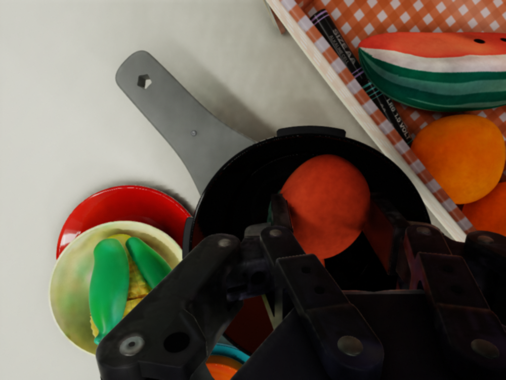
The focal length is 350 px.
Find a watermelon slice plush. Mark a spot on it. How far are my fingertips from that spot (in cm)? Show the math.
Where the fingertips would meet: at (324, 211), depth ≈ 16.9 cm
Watermelon slice plush: at (474, 69), depth ≈ 19.1 cm
Ahead = object depth − fingertip depth = 19.1 − 16.9 = 2.2 cm
Right of the fingertips ≈ 8.7 cm
Down from the fingertips ≈ -7.7 cm
Distance = √(ahead² + right² + down²) = √(2.2² + 8.7² + (-7.7)²) = 11.8 cm
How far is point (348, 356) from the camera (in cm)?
6.6
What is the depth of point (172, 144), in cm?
17.0
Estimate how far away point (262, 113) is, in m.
0.238
